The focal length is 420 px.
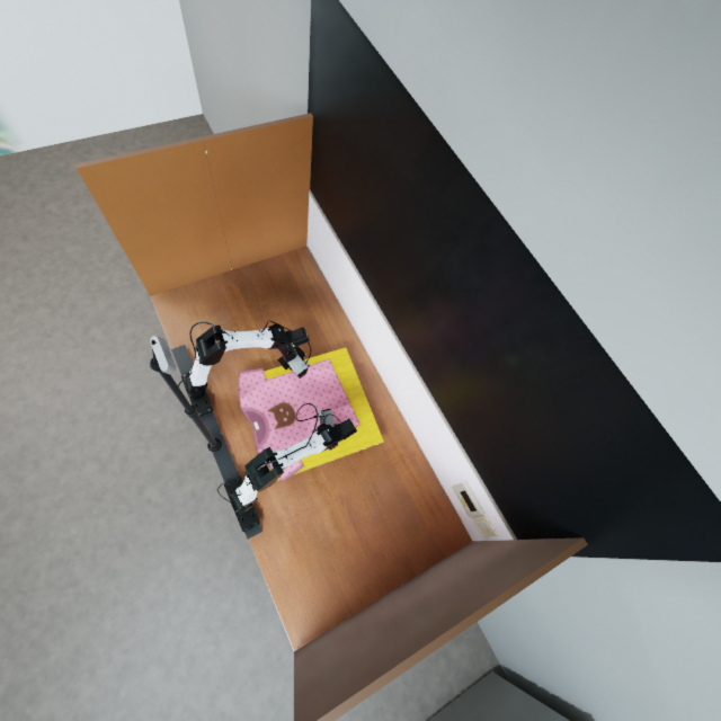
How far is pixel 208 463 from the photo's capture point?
94.77 inches

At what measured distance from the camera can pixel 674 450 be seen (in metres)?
0.747

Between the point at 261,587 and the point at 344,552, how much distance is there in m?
0.837

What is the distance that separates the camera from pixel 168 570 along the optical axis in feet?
7.126

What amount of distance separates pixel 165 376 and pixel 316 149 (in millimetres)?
1095

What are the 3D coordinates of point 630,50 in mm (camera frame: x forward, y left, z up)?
(570, -363, 417)

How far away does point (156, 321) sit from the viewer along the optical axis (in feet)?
8.870

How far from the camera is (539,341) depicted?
946 mm

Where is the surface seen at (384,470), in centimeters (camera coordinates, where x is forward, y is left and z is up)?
(179.2, -10.2, -46.5)

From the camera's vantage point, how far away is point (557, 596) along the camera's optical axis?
1420 mm

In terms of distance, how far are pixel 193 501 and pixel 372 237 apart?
174.7 centimetres

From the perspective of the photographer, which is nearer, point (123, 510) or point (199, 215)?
point (199, 215)

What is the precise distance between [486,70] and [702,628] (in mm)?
1237

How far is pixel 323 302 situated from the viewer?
207.7 cm

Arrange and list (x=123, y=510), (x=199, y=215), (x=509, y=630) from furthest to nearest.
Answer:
(x=123, y=510), (x=509, y=630), (x=199, y=215)

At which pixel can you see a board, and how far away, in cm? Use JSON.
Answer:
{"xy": [343, 366], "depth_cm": 186.6}

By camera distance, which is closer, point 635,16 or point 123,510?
point 635,16

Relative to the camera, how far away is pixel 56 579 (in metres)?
2.090
